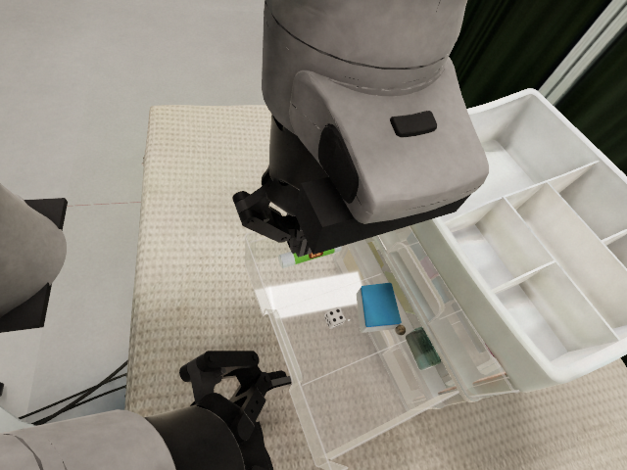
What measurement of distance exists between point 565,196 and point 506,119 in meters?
0.091

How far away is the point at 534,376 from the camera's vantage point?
22.0 centimetres

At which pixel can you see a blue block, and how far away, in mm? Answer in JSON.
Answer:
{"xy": [381, 315], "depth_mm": 346}

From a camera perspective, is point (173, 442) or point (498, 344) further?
point (498, 344)

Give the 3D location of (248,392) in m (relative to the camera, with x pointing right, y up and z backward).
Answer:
(-0.048, -0.115, -0.252)

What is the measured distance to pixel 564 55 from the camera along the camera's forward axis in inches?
22.58

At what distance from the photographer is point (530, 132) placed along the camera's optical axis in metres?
0.328

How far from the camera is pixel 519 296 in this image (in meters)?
0.264

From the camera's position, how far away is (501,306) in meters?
0.231

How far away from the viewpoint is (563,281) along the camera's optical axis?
0.236m

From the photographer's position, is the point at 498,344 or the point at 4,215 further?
the point at 4,215

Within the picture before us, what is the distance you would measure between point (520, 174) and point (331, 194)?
270 millimetres

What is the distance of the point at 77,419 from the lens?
145 mm

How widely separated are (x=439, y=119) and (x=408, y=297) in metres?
0.207

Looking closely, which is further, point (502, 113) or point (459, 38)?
point (459, 38)

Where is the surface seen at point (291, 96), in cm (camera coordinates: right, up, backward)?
(-1.0, 6.2, -15.3)

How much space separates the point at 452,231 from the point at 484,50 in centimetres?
71.9

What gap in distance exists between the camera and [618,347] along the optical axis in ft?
0.688
